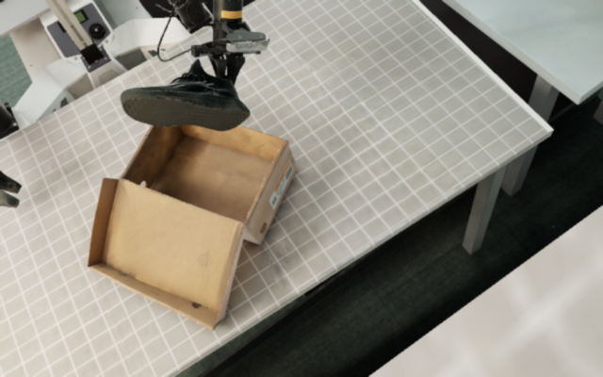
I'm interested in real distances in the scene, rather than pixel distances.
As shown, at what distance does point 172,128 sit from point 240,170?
19.6cm

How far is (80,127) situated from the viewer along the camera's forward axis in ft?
4.907

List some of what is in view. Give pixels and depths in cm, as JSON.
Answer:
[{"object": "brown cardboard shoe box", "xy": [164, 257], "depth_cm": 122.4}, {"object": "black shoe", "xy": [198, 91], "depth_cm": 105.4}]

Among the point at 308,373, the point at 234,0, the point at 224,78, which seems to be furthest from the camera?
the point at 308,373

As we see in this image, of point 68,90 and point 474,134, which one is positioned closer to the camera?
point 474,134

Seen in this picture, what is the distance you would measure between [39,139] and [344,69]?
81.9cm

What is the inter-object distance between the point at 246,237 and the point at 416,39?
2.236 ft

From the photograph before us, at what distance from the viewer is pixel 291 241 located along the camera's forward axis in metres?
1.252

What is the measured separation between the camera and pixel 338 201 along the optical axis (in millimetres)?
1281

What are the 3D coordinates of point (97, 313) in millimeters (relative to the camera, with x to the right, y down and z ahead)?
(-444, 272, 1242)

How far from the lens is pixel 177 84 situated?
104.0cm

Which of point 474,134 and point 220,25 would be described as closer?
point 220,25

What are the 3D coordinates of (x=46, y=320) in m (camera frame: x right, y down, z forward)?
(-0.559, 0.290, 1.252)

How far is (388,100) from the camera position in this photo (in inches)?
54.69

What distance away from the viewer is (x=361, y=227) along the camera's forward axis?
4.078ft

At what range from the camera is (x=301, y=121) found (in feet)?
4.591

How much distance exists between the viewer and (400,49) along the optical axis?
4.781 feet

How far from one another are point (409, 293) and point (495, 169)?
76.5 centimetres
